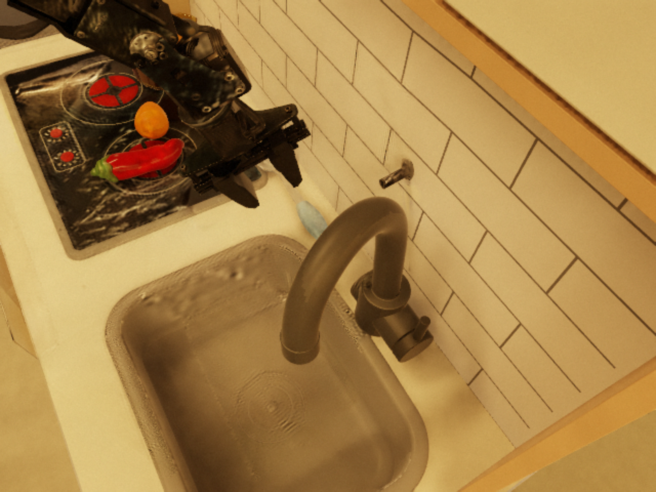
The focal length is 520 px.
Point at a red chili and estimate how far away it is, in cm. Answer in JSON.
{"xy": [107, 167], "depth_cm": 47.6}
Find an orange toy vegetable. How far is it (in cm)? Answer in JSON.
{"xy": [154, 127], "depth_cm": 50.8}
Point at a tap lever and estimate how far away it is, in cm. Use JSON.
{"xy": [414, 343], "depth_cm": 37.8}
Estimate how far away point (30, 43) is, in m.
0.608
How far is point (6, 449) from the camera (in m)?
0.985
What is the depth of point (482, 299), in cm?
34.4
